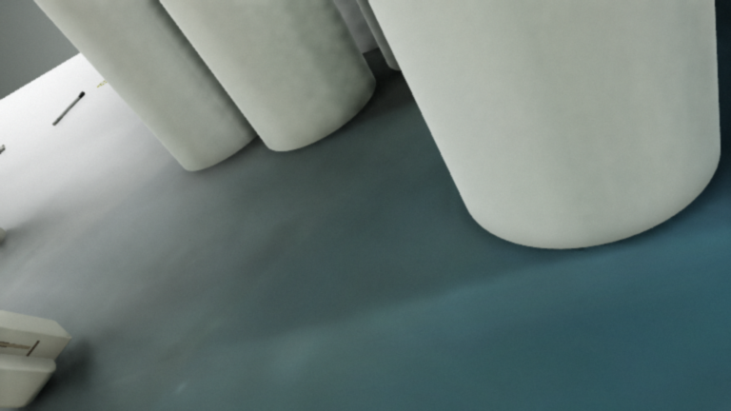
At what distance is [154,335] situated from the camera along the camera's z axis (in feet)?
0.704

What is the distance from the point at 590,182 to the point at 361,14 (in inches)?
9.85

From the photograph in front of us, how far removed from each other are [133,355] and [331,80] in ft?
0.557

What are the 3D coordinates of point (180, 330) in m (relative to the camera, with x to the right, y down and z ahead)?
(-0.081, 0.055, 0.208)

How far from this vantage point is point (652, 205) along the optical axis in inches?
5.16

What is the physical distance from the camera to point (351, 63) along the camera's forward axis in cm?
27.5

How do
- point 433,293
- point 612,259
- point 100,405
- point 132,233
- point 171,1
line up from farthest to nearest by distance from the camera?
1. point 132,233
2. point 171,1
3. point 100,405
4. point 433,293
5. point 612,259

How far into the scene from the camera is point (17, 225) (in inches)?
17.88

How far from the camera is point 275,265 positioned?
0.688 ft

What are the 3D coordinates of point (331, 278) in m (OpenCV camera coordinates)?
(-0.013, 0.029, 0.186)

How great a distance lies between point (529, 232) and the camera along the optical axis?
146 mm

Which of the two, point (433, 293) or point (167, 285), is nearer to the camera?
point (433, 293)

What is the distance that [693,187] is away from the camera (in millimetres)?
134

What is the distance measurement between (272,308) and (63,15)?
21.6 centimetres

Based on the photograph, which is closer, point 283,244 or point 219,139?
point 283,244

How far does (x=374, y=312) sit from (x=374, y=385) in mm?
27

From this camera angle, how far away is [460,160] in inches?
5.64

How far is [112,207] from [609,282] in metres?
0.352

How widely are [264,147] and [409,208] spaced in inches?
5.88

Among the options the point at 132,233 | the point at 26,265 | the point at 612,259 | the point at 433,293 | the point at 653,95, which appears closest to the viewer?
the point at 653,95

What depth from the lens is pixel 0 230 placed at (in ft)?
1.467

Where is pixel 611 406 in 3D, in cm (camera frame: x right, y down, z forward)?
(5.6, 4.6, 10.9)

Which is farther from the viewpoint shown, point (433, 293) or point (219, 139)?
point (219, 139)
